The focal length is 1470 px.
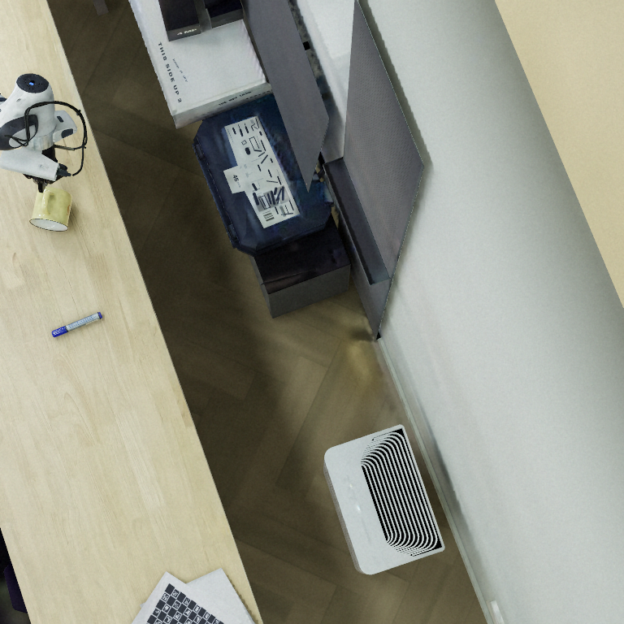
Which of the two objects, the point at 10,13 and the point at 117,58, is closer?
the point at 10,13

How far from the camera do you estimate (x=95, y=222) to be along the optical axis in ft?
11.883

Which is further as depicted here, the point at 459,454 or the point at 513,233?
the point at 459,454

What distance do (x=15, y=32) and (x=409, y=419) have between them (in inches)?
59.96

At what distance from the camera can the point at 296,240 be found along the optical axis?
12.834ft

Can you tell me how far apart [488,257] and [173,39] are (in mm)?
1847

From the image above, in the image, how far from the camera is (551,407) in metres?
2.166

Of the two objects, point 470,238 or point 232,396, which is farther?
point 232,396

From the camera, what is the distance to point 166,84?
3.823m

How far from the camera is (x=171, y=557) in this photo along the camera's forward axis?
347.9cm

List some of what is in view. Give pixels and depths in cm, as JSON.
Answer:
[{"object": "black box", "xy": [306, 272], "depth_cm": 389.7}, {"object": "yellow mug", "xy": [55, 199], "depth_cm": 354.4}, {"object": "air purifier", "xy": [372, 462], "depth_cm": 373.4}]

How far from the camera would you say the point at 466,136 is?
2053 mm

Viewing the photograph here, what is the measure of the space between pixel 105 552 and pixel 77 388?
1.309 feet

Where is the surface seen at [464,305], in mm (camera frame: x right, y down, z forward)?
(270, -11, 2601)

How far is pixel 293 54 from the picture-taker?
3.349 m

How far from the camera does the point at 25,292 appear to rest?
11.792ft

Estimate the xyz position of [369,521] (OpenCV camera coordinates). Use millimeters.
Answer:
(144, 524, 3681)

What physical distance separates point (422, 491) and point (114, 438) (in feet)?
2.594
